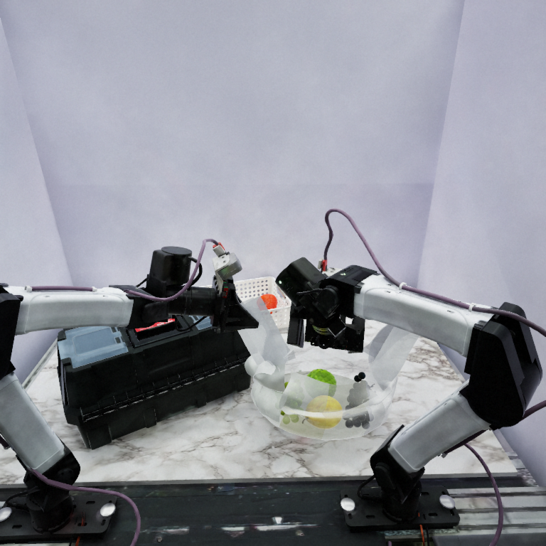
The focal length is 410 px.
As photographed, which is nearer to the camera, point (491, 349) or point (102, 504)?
point (491, 349)

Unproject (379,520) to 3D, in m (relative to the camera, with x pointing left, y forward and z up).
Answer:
(-0.184, 0.712, -0.428)

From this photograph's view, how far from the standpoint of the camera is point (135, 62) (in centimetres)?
111.2

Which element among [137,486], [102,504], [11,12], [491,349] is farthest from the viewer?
[11,12]

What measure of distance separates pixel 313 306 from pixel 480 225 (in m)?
0.591

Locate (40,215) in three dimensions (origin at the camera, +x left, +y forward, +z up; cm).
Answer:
(69.2, 122.0, 17.2)

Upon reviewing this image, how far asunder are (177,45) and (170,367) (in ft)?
2.753

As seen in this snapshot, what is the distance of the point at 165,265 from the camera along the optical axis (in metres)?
0.726

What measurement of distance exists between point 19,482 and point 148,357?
1.107 feet

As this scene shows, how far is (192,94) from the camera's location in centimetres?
115.1

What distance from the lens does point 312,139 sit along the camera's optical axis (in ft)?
3.991

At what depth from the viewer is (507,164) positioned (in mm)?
908

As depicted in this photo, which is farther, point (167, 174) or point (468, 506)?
point (167, 174)

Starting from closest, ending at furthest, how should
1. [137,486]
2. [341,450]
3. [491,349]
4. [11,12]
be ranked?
[491,349] < [137,486] < [341,450] < [11,12]

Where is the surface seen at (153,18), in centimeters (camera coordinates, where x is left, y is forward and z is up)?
(30.9, 106.7, 66.2)

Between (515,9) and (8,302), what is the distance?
108.9 cm

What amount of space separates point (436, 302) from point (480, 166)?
0.636m

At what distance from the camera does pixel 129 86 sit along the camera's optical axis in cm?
113.7

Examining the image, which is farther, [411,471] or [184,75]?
[184,75]

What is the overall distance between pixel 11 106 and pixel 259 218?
2.433 ft

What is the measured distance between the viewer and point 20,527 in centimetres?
70.7

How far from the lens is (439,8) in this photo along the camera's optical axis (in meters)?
1.077

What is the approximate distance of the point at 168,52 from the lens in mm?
1103
